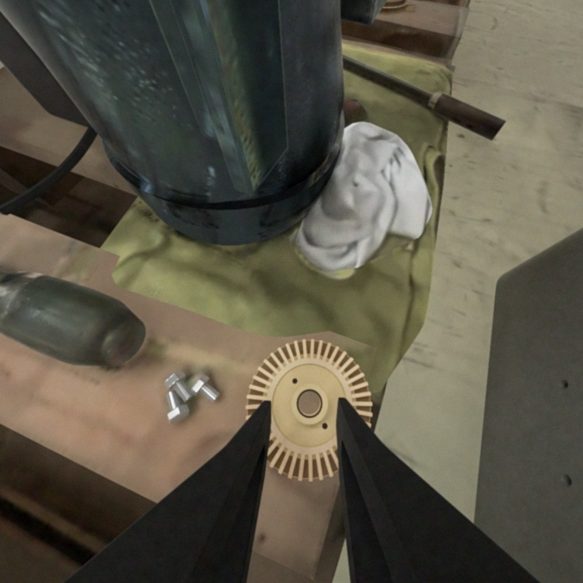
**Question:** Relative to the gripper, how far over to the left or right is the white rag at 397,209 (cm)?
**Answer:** right 5.1 cm

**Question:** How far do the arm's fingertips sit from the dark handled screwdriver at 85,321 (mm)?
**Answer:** 100 mm

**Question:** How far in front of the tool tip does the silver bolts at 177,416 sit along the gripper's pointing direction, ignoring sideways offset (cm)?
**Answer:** 0.8 cm

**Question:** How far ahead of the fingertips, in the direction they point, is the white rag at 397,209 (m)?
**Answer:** 0.060 m

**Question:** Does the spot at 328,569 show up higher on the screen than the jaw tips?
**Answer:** nope

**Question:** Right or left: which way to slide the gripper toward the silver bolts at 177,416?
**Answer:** left

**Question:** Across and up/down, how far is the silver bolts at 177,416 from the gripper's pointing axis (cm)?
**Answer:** left 5.8 cm, down 1.0 cm

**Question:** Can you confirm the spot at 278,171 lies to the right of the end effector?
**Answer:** nope

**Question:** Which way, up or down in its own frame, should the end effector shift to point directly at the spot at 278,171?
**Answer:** up

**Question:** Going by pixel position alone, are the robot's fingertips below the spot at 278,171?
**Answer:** yep

